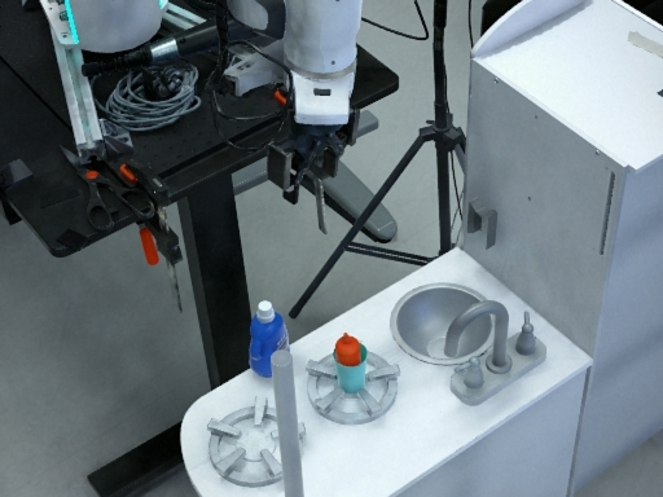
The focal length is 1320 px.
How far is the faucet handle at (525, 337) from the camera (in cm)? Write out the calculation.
Real size ~ 6.6 cm
Opposite edges: (525, 310), (525, 355)
Apparent size = 355 - 310 = 45 px
Distance from the camera = focal length * real size / apparent size = 1320 * 6.6 / 45 = 193.6 cm
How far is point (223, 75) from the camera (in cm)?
162.5
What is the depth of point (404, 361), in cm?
194.7
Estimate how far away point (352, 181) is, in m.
2.82
